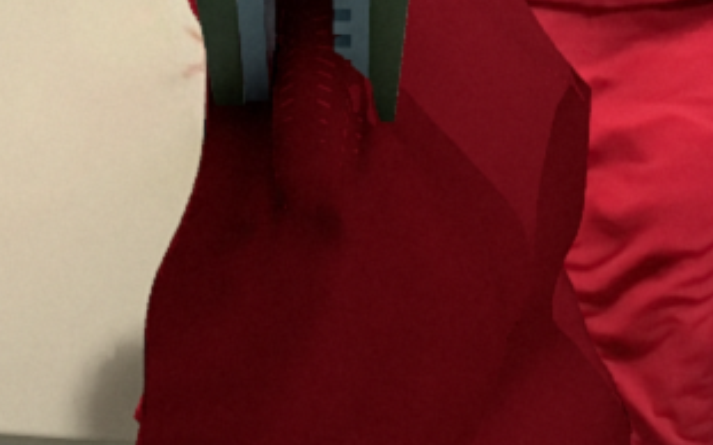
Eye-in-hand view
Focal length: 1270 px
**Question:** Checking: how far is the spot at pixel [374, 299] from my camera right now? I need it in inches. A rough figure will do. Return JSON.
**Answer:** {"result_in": 6}

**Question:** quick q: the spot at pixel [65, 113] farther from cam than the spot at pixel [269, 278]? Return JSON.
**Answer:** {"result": true}

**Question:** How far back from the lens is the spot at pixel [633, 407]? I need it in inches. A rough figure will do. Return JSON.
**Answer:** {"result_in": 20}

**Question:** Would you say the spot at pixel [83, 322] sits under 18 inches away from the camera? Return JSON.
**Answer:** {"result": false}

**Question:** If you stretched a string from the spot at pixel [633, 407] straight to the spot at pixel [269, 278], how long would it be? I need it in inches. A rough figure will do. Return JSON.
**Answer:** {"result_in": 15}

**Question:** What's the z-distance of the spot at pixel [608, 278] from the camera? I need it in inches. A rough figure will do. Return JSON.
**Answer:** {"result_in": 20}

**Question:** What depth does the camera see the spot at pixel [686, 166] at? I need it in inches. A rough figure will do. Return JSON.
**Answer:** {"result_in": 19}

